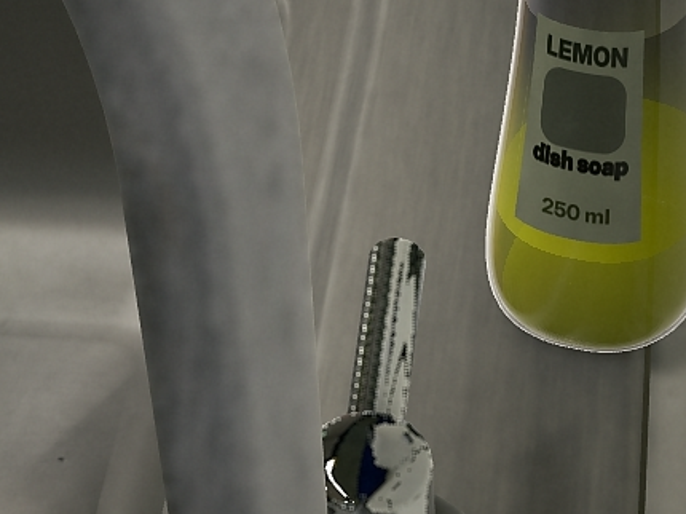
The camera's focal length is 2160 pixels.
Tell me which of pixel (386, 29) and the yellow dish soap bottle located at (603, 117) sits nearer to the lens. the yellow dish soap bottle located at (603, 117)
Tell me which of pixel (503, 332) and the faucet spout located at (246, 340) sits nearer to the lens. the faucet spout located at (246, 340)
Tell me which of pixel (492, 383) and pixel (254, 80) sits nearer to the lens. pixel (254, 80)
